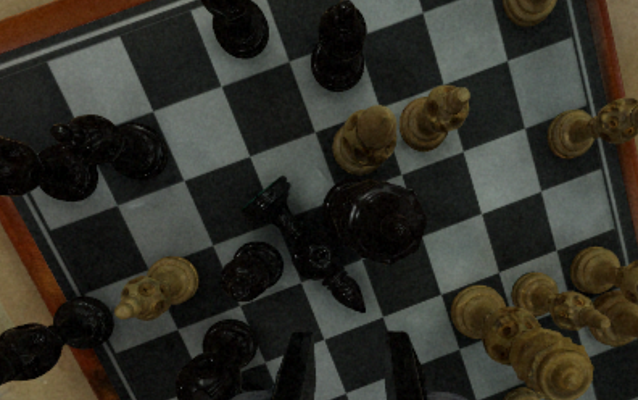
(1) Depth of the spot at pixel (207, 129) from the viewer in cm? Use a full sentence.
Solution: The z-distance from the camera to the spot at pixel (207, 129) is 23.5 centimetres.
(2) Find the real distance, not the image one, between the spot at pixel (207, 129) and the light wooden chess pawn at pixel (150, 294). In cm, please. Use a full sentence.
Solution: In the real scene, the spot at pixel (207, 129) and the light wooden chess pawn at pixel (150, 294) are separated by 9.7 centimetres, point to point.
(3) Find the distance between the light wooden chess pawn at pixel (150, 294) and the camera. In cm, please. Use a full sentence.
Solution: From where the picture was taken, the light wooden chess pawn at pixel (150, 294) is about 18.6 centimetres away.
